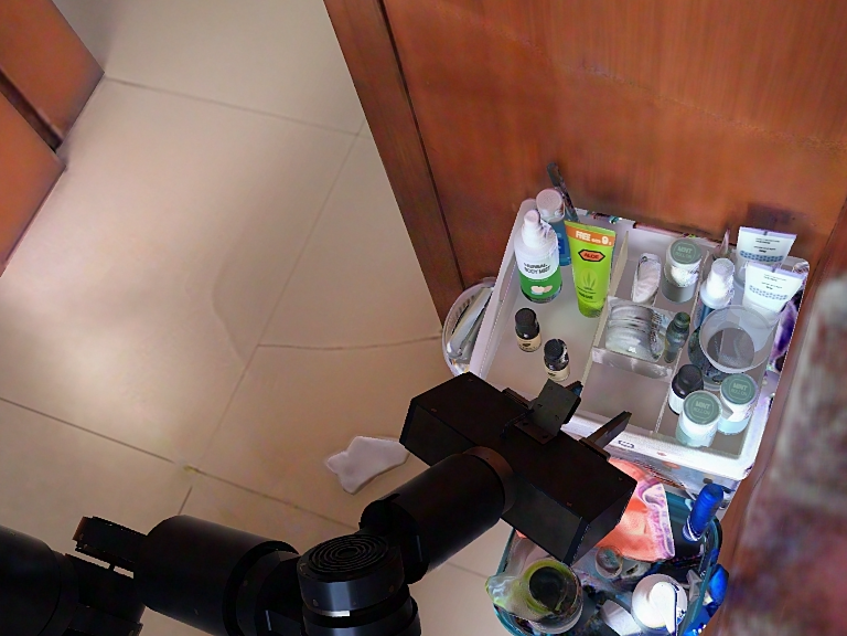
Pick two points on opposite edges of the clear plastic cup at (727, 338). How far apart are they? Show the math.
Actual size: about 6.1 cm
Edge pixels: (699, 338), (773, 338)
Size in the image = 773 - 699 = 74 px
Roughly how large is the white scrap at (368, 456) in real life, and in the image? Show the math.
Actual size: about 8.9 cm
Edge pixels: (338, 476), (393, 441)
Size in the image = sqrt((393 - 338)^2 + (476 - 441)^2) = 65 px
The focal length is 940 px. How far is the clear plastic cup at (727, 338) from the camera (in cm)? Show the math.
Distance = focal length * actual size / size in the image = 940 * 6.1 / 74 = 77.5 cm
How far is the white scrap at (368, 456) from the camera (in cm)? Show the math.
Distance = focal length * actual size / size in the image = 940 * 8.9 / 65 = 128.7 cm
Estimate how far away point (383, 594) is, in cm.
54.2
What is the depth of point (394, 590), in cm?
54.9
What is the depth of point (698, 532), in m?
0.939
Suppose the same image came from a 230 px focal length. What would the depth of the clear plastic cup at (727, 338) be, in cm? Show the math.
Distance = focal length * actual size / size in the image = 230 * 6.1 / 74 = 19.0 cm
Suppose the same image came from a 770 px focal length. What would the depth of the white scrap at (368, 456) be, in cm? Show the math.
Distance = focal length * actual size / size in the image = 770 * 8.9 / 65 = 105.4 cm
